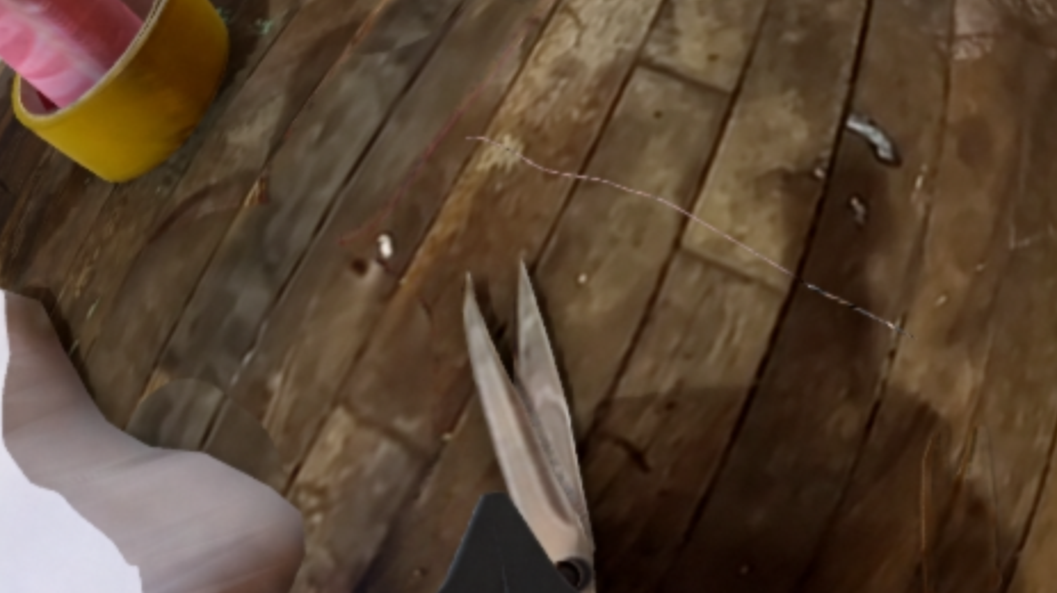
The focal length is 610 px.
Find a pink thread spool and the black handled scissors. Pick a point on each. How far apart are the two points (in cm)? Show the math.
Pink thread spool: at (26, 21), depth ≈ 16.2 cm
Black handled scissors: at (530, 461), depth ≈ 15.3 cm
Offset across the image ≈ 21.9 cm
Depth offset = 16.2 − 15.3 = 0.9 cm
Total distance = √(offset across the image² + depth offset²) = √(21.9² + 0.9²) = 21.9 cm
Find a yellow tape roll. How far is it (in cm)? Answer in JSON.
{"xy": [170, 90], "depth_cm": 20.7}
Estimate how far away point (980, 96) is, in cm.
16.2
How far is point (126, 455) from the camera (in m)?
0.176
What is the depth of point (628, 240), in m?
0.174
